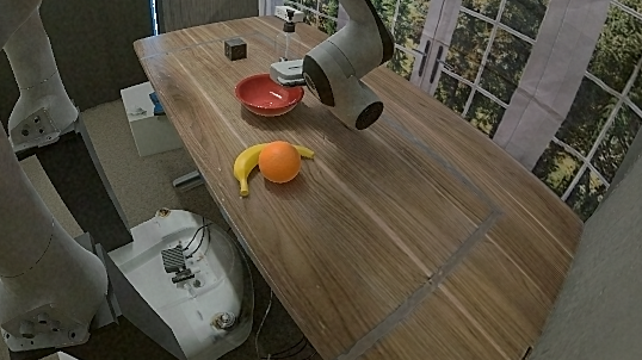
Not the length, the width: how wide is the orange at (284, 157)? approx. 7.3 cm
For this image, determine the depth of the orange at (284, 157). approx. 52.3 cm
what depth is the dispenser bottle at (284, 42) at approx. 73.5 cm
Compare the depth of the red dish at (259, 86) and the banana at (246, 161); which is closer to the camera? the banana
